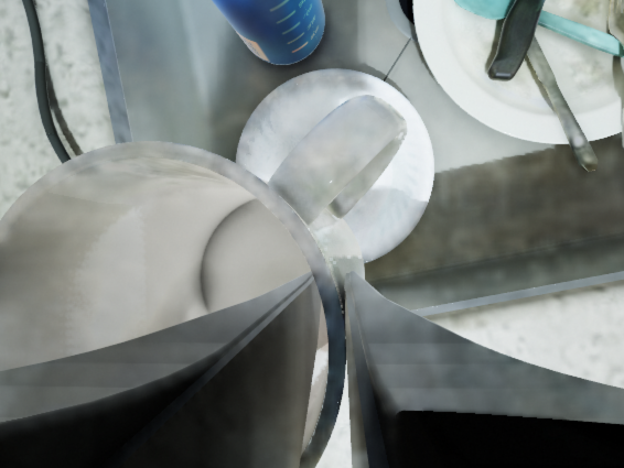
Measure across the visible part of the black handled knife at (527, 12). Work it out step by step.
Real span ~ 2.7 cm
Edges: (511, 7), (540, 17)
Span in the image = sqrt((540 - 511)**2 + (17 - 7)**2) = 31 px
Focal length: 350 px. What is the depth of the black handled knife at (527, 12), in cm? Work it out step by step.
Depth = focal length * real span / span in the image = 350 * 2.7 / 31 = 30.5 cm
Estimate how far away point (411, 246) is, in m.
0.36
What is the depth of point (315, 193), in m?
0.08
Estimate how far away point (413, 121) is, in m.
0.32
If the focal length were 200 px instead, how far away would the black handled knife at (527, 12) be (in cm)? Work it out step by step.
Depth = focal length * real span / span in the image = 200 * 2.7 / 31 = 17.4 cm
